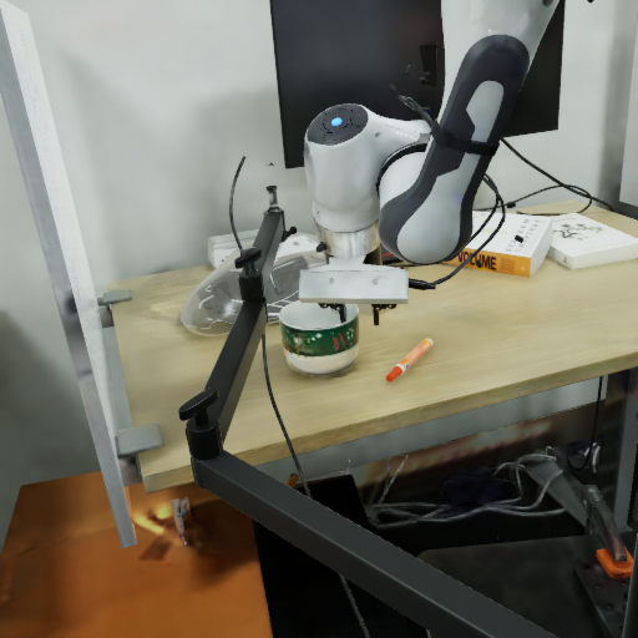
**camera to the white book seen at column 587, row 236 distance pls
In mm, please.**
1440

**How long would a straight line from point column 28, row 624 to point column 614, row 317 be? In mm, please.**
1006

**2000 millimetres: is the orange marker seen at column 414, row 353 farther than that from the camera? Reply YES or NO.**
NO

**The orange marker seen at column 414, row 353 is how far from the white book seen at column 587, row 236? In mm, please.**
598

